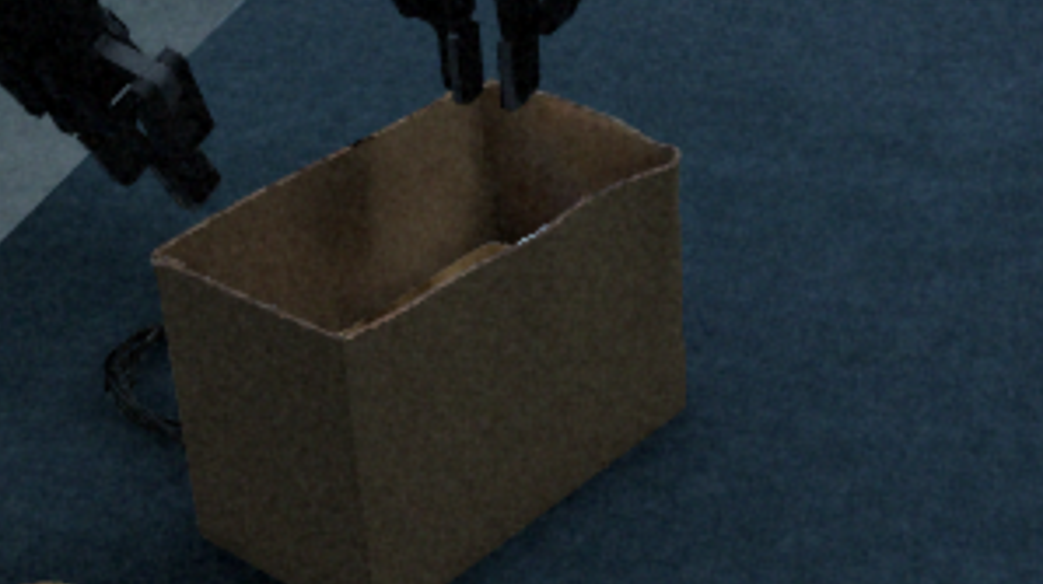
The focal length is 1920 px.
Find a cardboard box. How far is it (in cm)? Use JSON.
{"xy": [495, 389], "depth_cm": 90.8}
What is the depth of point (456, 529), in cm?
91.0
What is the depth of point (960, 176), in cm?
129.1
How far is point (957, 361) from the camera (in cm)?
108.7
